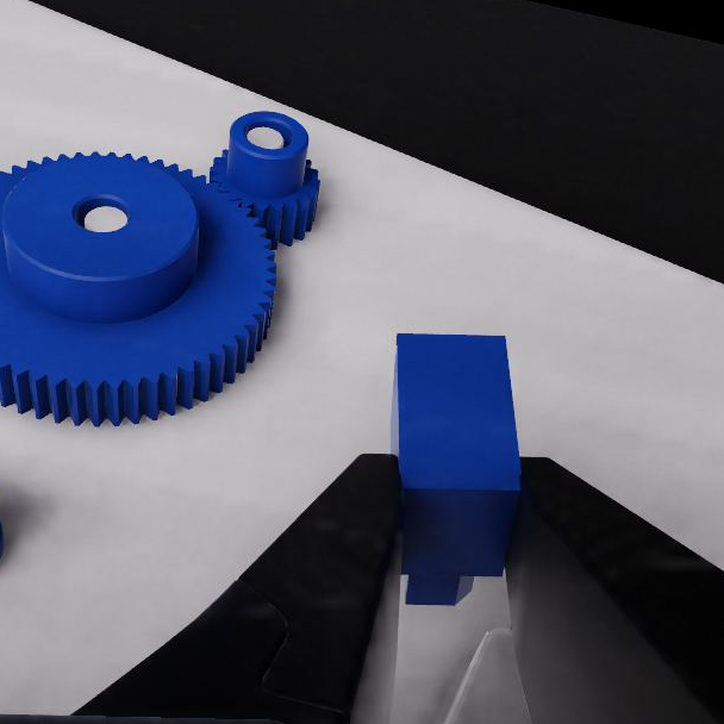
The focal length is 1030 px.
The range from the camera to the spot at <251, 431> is 17.9 centimetres.
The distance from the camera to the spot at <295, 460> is 17.6 centimetres.
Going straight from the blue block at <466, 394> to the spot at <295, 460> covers 7.3 centimetres.
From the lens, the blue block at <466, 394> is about 10.8 centimetres away.
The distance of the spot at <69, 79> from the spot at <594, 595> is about 20.1 centimetres.
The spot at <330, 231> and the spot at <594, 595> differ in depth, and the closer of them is the spot at <594, 595>.
